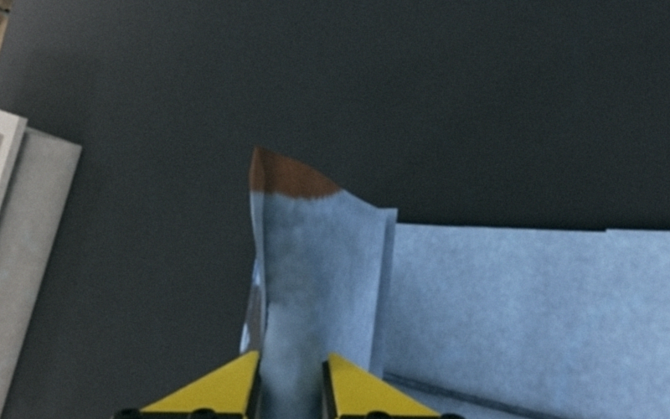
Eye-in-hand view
The depth of the surface at (x=242, y=166) is 36.6 cm.
The depth of the surface at (x=480, y=236) is 24.9 cm.
The depth of the surface at (x=451, y=375) is 24.8 cm.
The depth of the surface at (x=79, y=332) is 46.2 cm.
The depth of the surface at (x=136, y=293) is 41.8 cm.
